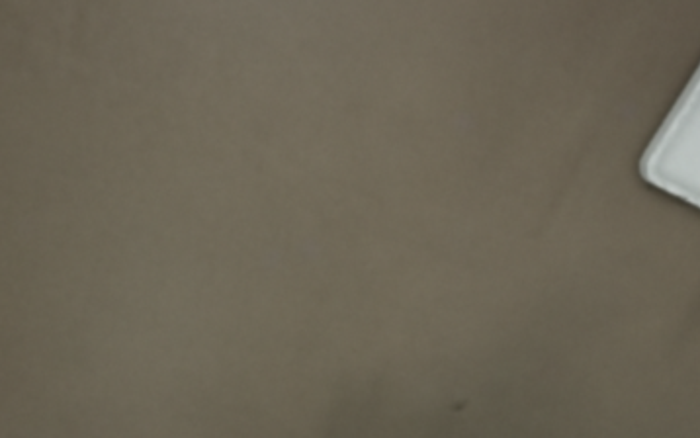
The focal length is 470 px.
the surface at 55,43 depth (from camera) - 24.5 cm
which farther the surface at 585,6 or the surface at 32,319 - The surface at 32,319
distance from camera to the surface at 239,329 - 28.9 cm
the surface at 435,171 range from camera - 25.6 cm
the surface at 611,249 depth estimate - 26.6 cm
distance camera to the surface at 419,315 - 28.3 cm
